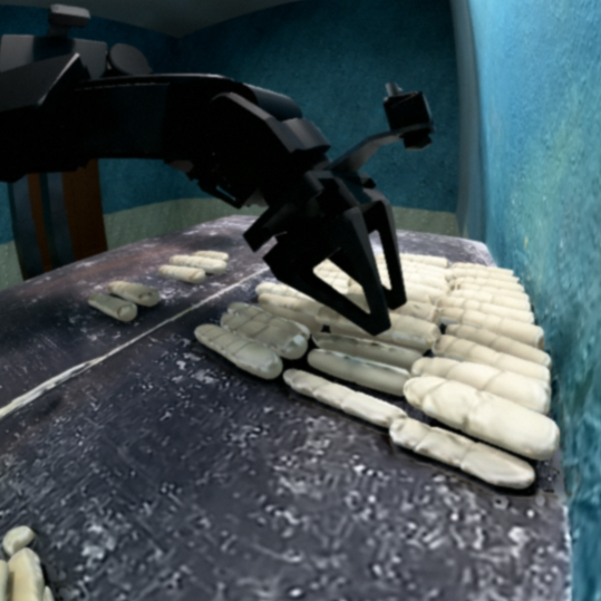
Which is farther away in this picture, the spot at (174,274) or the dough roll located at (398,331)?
The spot at (174,274) is deeper.
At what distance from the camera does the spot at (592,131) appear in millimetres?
It's about 112 millimeters away.
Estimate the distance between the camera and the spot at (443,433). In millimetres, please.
Looks like 141 millimeters.
